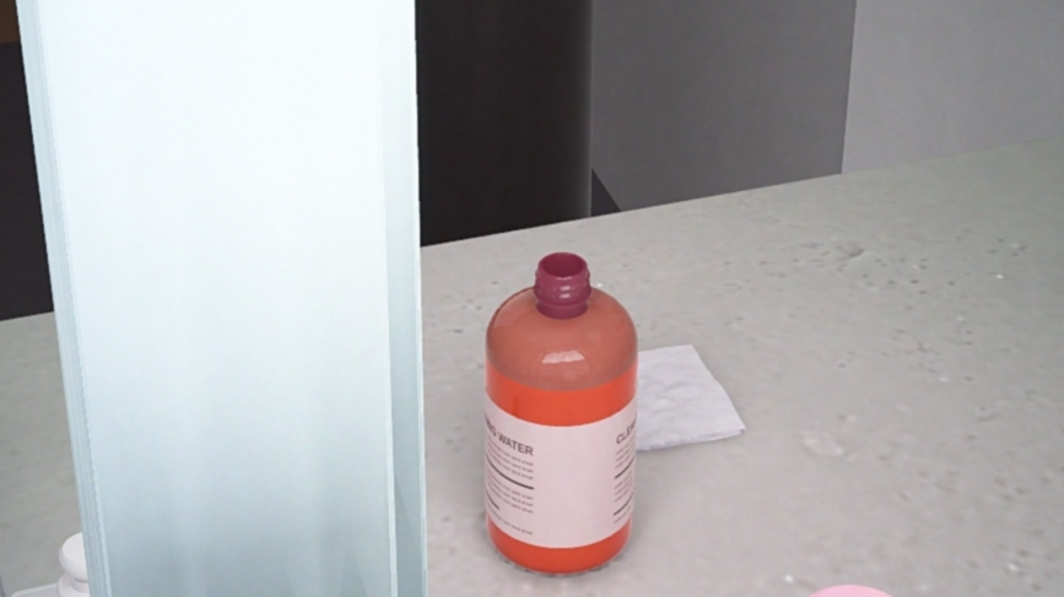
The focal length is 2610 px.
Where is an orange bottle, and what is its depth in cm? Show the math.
Pixel: (563, 501)
Edge pixels: (561, 252), (561, 574)
Size in pixels = 574 - 252 = 322 px
Actual size ≈ 15.4 cm
Depth = focal length × actual size / size in pixels = 2610 × 15.4 / 322 = 124.8 cm
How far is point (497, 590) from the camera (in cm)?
120.8
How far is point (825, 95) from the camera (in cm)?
237.2
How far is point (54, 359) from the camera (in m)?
1.35
